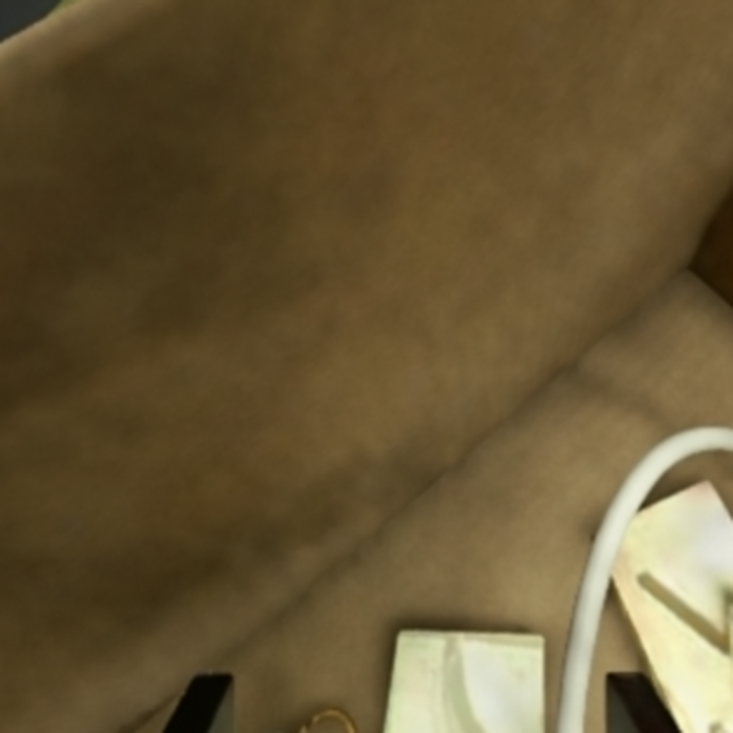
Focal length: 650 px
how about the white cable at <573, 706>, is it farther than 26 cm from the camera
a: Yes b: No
b
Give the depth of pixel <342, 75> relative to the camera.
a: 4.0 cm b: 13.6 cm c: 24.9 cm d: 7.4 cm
d
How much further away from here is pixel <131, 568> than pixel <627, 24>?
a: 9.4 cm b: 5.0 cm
b
